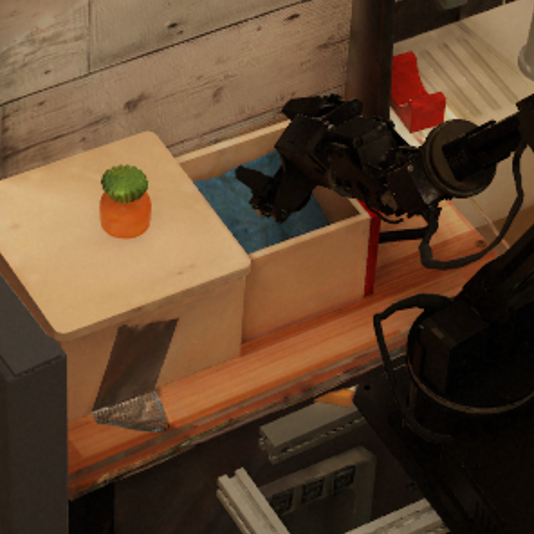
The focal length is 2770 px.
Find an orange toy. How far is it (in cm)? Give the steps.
Position in the image: (123, 219)
Edge pixels: (125, 165), (125, 239)
Apparent size = 239 - 165 = 74 px
Real size ≈ 5.3 cm
Depth = focal length * real size / apparent size = 2770 * 5.3 / 74 = 198.4 cm
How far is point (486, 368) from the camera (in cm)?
181.7
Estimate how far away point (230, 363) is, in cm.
200.2
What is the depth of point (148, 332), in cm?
193.1
